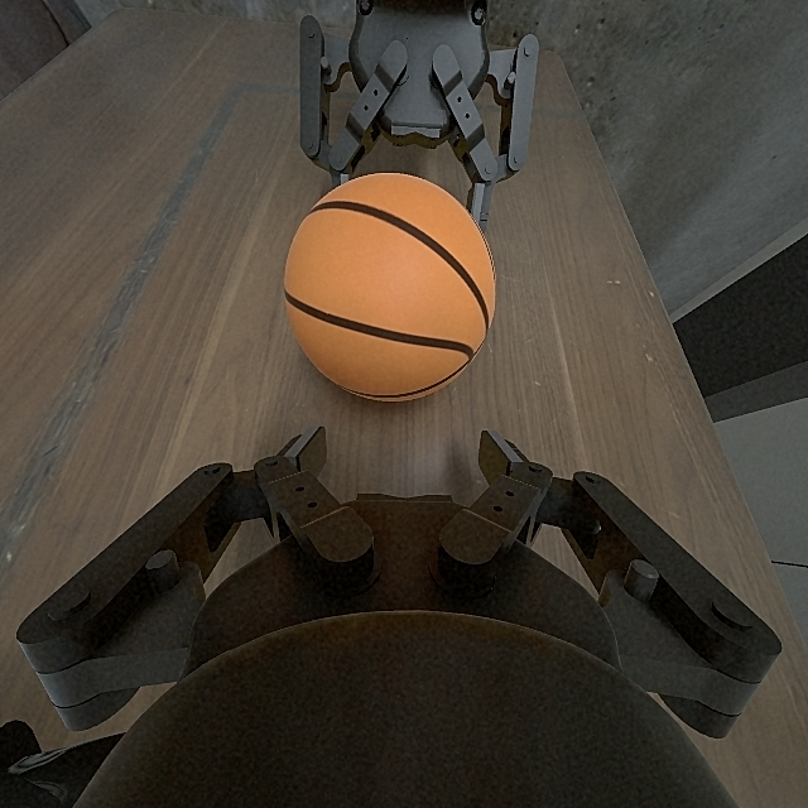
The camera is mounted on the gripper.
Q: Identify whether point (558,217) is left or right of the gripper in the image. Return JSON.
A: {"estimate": "right"}
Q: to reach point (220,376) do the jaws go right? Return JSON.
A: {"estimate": false}
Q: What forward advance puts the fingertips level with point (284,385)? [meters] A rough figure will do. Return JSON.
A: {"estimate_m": 0.05}
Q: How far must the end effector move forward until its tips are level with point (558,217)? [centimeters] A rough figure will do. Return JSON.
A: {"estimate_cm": 20}
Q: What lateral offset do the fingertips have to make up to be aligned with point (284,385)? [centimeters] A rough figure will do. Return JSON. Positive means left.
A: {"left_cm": 9}
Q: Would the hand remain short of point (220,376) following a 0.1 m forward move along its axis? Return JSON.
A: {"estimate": false}
